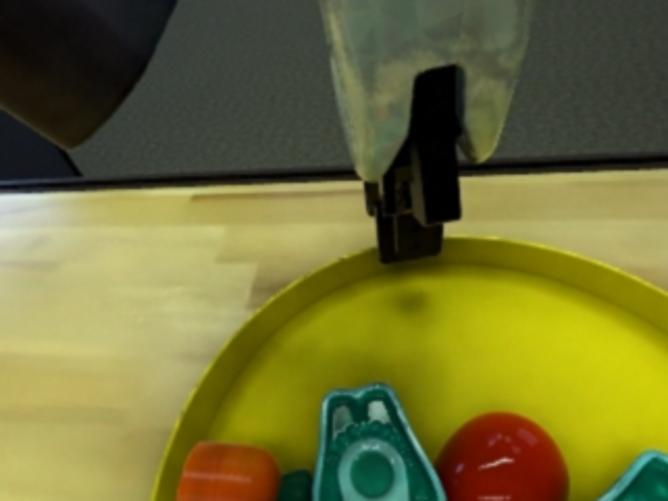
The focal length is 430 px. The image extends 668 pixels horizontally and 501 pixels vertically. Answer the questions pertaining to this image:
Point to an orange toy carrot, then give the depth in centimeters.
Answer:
(232, 489), 15.0 centimeters

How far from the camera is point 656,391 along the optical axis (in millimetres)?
189

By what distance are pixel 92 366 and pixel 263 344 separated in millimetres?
101

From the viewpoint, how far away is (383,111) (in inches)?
4.89

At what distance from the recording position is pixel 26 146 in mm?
1299

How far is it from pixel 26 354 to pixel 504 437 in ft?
0.851

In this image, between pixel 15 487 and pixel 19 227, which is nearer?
pixel 15 487

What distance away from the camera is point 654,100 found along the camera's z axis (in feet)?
5.246

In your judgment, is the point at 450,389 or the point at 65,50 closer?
the point at 65,50

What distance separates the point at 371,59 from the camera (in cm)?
11.3

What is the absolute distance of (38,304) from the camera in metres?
0.271

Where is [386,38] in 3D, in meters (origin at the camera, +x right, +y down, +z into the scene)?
(0.013, -0.055, 0.110)

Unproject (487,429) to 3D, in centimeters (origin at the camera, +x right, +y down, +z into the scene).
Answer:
(5.8, 6.8, 16.8)

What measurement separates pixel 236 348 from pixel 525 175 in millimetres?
221

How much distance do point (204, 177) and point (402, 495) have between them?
27.2cm

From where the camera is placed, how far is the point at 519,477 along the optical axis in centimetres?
15.3

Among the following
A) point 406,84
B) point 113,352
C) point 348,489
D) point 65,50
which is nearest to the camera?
point 65,50

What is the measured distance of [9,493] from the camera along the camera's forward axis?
194 millimetres
